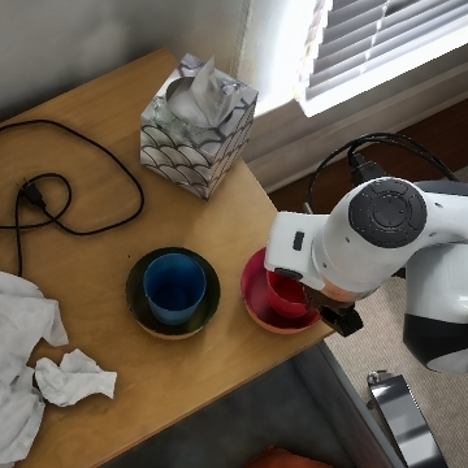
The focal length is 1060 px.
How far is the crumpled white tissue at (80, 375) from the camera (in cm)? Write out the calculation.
Physical span: about 8.7 cm
Edges: (37, 382), (106, 371)
Span in pixels = sqrt((106 - 37)^2 + (382 - 371)^2) = 70 px
Depth = focal length * physical span / span in pixels = 1060 * 8.7 / 70 = 131.7 cm
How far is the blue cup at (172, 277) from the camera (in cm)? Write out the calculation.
Physical span: about 8.6 cm
Edges: (165, 255), (187, 319)
Span in pixels = sqrt((187 - 165)^2 + (319 - 255)^2) = 68 px
Depth = focal length * physical span / span in pixels = 1060 * 8.6 / 68 = 134.1 cm
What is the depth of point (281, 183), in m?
2.275
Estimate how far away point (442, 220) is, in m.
0.994
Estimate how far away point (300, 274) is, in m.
1.111
